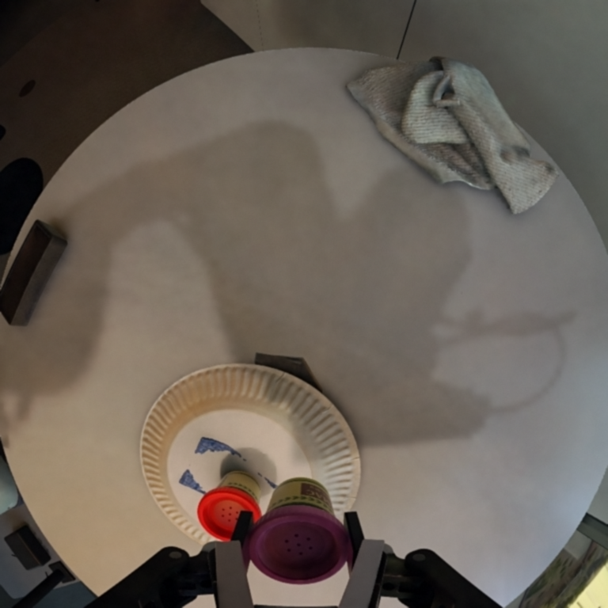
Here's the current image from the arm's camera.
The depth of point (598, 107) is 305mm.
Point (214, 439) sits 259mm from the camera.
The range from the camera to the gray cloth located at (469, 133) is 261mm.
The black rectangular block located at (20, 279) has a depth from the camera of 265mm.
